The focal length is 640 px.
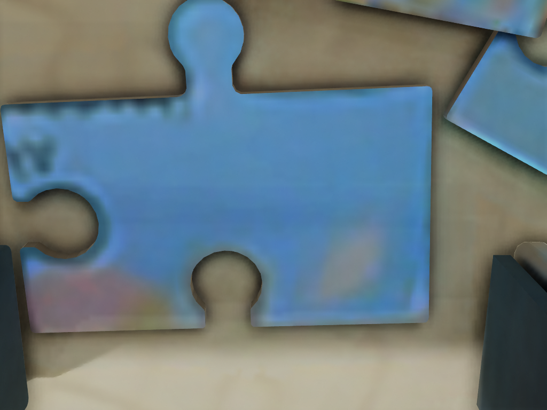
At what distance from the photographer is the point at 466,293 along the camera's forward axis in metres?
0.083

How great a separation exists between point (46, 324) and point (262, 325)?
0.027m

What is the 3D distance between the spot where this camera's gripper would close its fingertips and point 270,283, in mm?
6

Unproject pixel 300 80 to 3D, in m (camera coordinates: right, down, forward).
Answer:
(0.003, -0.014, 0.074)

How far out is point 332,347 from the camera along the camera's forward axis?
0.085 m

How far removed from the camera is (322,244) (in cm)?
7.7

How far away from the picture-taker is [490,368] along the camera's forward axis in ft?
0.245

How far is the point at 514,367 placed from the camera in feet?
0.221

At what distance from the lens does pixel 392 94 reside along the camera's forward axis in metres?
0.072

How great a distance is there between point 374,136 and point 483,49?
0.051 feet

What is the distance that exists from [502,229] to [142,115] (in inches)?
1.82

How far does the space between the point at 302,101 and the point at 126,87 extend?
0.067 ft

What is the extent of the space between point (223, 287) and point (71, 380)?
0.96 inches

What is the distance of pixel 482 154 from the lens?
0.077 metres

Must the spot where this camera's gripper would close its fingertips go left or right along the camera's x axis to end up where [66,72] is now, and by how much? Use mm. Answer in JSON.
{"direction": "left", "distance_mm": 21}

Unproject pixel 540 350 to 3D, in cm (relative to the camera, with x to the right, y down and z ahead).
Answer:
(2.5, 1.4, 6.1)

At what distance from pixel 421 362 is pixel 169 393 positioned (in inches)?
1.34

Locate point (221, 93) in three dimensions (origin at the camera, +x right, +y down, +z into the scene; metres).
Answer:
(-0.006, -0.013, 0.072)

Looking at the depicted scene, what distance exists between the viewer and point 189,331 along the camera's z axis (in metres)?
0.084

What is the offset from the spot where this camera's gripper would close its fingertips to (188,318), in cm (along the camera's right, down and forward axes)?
(-0.8, -0.1, 0.2)

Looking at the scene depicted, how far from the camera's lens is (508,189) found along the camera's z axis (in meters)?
0.079
